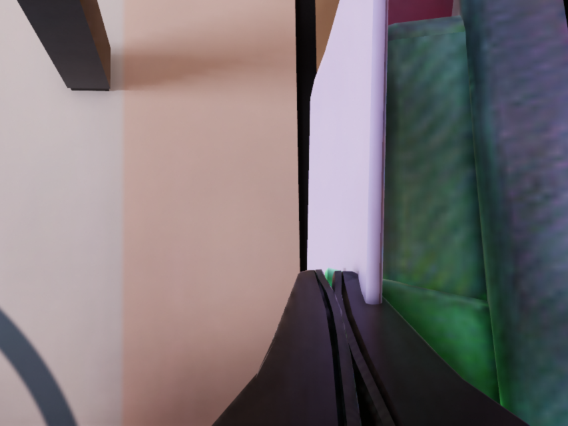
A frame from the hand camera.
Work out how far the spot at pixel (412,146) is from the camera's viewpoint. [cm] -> 11.5 cm
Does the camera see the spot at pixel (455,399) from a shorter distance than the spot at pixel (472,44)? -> yes
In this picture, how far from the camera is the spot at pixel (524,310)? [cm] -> 10.1 cm
